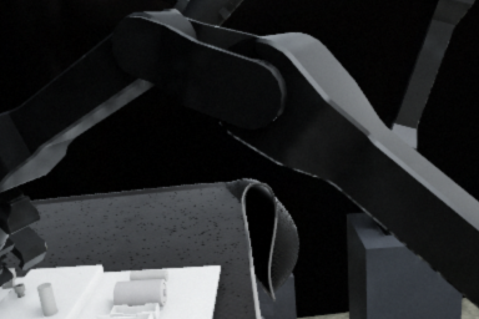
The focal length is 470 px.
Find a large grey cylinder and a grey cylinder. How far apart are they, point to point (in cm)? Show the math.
Large grey cylinder: pixel (149, 293), depth ~ 56.0 cm
Grey cylinder: pixel (45, 287), depth ~ 54.7 cm
Offset across the image ~ 11.8 cm
Depth offset = 56.0 - 54.7 = 1.3 cm
Straight-line distance = sqrt(offset across the image**2 + depth offset**2) = sqrt(11.8**2 + 1.3**2) = 11.9 cm
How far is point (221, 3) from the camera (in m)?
0.631
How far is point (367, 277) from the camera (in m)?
0.699
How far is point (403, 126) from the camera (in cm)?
68.1
